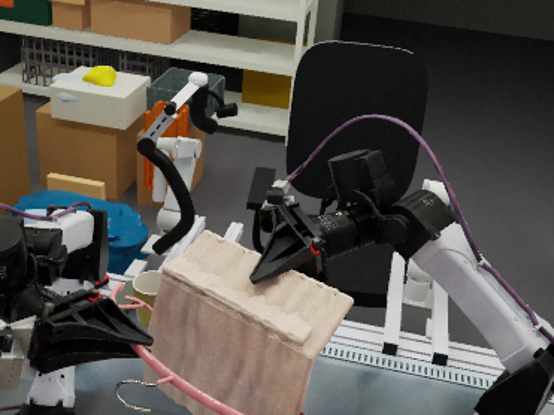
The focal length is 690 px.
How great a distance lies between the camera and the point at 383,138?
2.407 meters

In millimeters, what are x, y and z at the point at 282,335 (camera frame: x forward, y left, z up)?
(791, -7, -144)

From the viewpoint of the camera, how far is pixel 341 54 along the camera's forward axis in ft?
7.611

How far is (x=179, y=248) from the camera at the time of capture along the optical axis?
1710mm

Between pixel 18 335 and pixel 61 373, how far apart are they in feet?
1.147

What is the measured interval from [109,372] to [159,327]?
501 millimetres

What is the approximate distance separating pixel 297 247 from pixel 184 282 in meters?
0.150

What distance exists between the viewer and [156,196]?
5.127ft

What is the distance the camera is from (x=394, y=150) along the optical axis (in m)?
2.419

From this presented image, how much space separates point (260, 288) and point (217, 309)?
5.8cm

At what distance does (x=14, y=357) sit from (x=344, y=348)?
2.878 feet

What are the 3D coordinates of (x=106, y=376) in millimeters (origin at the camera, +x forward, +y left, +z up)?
(1352, 328, -326)

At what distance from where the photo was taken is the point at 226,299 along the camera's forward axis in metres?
0.840

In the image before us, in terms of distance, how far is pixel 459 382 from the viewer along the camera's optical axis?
4.652 ft

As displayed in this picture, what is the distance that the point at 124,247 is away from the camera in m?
2.715

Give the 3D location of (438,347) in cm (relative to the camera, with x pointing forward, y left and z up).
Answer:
(146.0, -33.7, -29.1)

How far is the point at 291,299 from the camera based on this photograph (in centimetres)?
82.2
